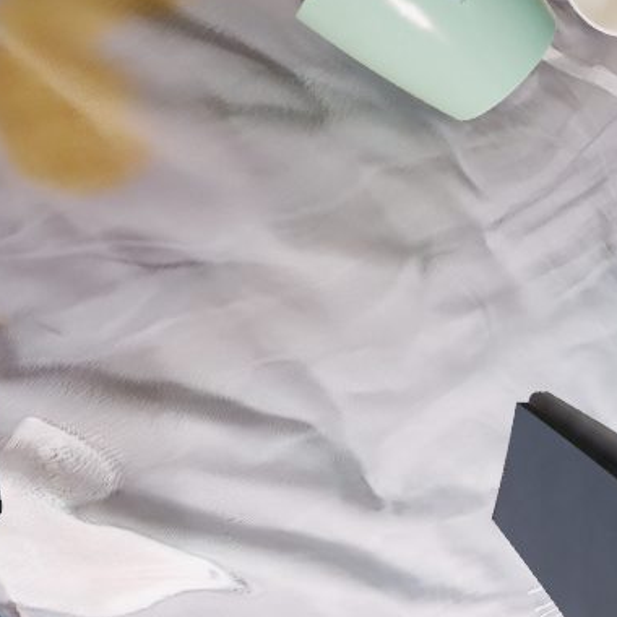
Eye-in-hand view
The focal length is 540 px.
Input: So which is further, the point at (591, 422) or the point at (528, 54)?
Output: The point at (528, 54).
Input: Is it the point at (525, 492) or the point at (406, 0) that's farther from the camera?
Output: The point at (406, 0).
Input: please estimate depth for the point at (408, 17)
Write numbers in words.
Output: One hundred eighty-seven millimetres.
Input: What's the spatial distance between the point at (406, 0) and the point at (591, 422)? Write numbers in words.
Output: One hundred seventy-six millimetres.
